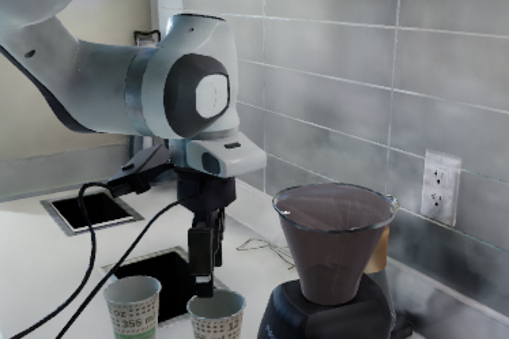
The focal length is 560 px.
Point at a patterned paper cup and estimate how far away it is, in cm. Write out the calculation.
Location: (219, 334)
Edge pixels: (193, 333), (240, 333)
Apparent size = 240 - 193 = 47 px
Real size ≈ 7.0 cm
Distance from the camera = focal length × real size / apparent size = 560 × 7.0 / 47 = 83.4 cm
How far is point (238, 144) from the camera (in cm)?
66.8
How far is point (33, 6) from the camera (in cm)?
38.9
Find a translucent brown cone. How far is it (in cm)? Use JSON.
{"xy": [324, 213], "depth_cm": 60.3}
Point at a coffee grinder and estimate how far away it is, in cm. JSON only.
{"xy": [343, 321], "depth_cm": 63.8}
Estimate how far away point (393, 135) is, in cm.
97.9
